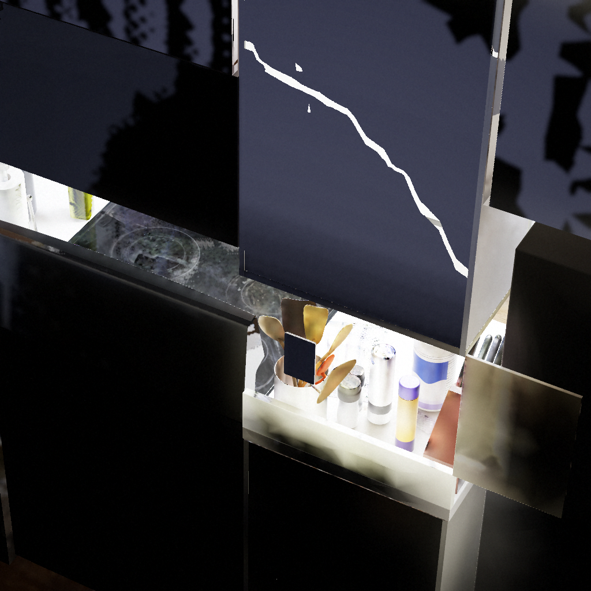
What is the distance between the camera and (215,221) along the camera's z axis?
381.2cm

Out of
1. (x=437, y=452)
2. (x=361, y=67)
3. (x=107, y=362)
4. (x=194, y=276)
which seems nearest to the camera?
(x=361, y=67)

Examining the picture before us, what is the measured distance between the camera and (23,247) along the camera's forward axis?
13.973ft

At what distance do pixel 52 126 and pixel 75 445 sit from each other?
102.5 cm

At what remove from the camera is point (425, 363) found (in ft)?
13.55

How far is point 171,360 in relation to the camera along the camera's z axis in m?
4.21

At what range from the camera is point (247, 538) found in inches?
173.64

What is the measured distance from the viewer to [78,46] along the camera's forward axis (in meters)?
3.71

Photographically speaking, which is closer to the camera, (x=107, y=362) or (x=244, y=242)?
(x=244, y=242)

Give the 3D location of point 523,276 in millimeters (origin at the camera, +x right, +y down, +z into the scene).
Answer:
(454, -38, 3502)

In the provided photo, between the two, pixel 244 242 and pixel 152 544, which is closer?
pixel 244 242

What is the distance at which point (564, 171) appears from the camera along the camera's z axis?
327.6 centimetres

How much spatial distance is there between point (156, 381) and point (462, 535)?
2.691 ft

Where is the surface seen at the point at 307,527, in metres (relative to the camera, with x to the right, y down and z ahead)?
(0.029, 0.561, 4.267)

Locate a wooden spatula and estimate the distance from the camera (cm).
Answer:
(314, 332), 410.3 cm

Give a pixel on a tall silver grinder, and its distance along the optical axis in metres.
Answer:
(384, 381), 4.098 metres

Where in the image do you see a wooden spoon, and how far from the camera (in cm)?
[273,330], 413.3 cm

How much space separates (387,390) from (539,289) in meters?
0.71

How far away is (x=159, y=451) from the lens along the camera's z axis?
14.500 ft

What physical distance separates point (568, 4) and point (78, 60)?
1.15 m
